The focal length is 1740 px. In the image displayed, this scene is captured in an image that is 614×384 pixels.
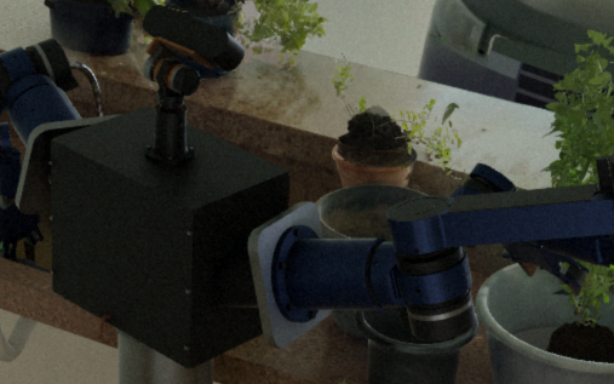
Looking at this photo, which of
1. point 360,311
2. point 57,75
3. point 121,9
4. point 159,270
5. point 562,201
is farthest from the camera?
point 121,9

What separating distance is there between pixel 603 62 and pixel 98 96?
1.120 meters

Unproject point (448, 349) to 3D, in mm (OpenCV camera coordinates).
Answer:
(233, 258, 2850)

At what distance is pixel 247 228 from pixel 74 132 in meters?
0.296

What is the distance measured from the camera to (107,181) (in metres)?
2.351

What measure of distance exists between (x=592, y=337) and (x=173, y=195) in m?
0.970

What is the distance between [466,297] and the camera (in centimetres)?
218.9

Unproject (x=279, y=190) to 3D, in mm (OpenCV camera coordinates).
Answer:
(-38, -2, 2359)

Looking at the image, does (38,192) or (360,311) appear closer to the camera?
(38,192)

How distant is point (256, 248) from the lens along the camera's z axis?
2226mm

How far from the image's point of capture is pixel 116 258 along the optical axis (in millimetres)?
2387

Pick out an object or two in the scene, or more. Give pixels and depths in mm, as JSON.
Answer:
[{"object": "leafy green plant", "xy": [574, 149], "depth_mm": 3031}, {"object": "metal tap", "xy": [87, 73], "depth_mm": 3553}]

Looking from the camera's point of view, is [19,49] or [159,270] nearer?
[159,270]

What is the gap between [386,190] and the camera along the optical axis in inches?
125.00

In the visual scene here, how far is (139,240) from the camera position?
7.673 feet

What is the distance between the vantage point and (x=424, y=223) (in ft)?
7.005

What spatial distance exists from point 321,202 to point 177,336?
2.641 ft

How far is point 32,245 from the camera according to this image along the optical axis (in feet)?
11.289
